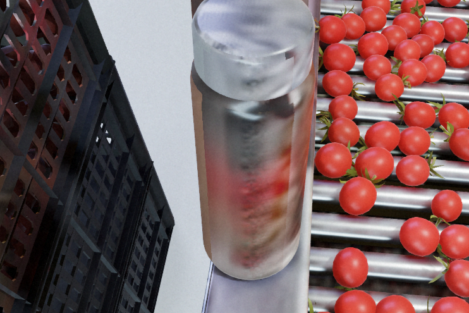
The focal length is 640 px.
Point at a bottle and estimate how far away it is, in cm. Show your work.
Position in the image: (257, 233)
Edges: (197, 169), (306, 170)
Size in the image = √((306 − 197)² + (170 − 169)²) = 109 px
Physical size ≈ 6.2 cm
Depth = focal length × physical size / size in the image = 640 × 6.2 / 109 = 36.4 cm
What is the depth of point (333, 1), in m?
0.702
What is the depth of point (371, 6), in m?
0.662
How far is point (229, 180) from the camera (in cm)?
34.8
